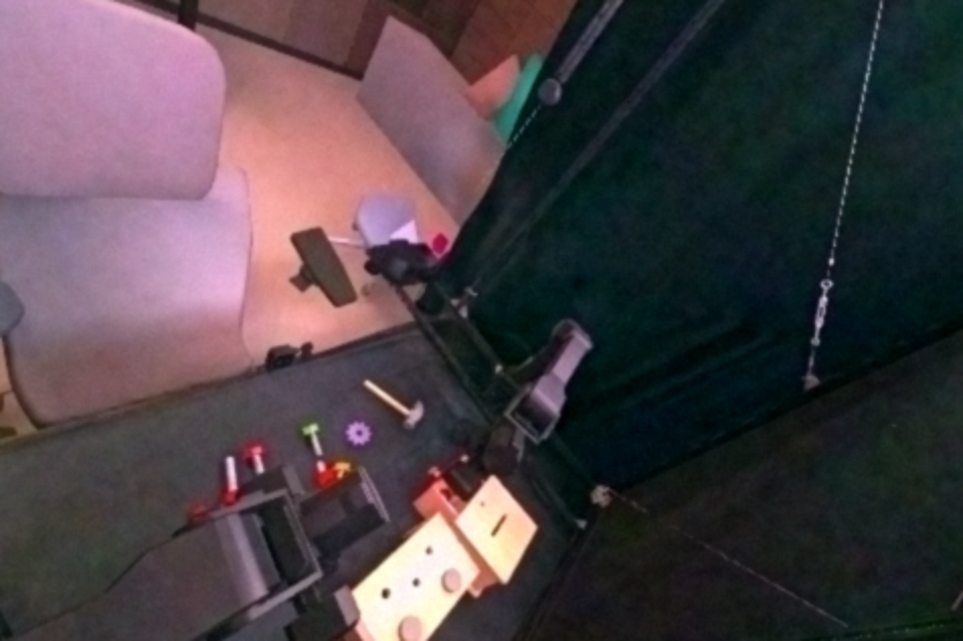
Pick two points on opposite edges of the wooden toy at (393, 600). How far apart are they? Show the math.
Physical size ≈ 13.1 cm
Endpoints: (365, 578), (432, 630)
Size in pixels = √((432 − 365)² + (630 − 578)²) = 85 px
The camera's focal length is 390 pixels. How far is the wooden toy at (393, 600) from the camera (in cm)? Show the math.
Distance from the camera = focal length × physical size / size in pixels = 390 × 13.1 / 85 = 60.1 cm
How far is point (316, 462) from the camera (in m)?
0.753
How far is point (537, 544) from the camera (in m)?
0.947
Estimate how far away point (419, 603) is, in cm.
59.8
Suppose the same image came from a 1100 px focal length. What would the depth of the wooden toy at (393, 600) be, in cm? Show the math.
Distance from the camera = focal length × physical size / size in pixels = 1100 × 13.1 / 85 = 169.5 cm
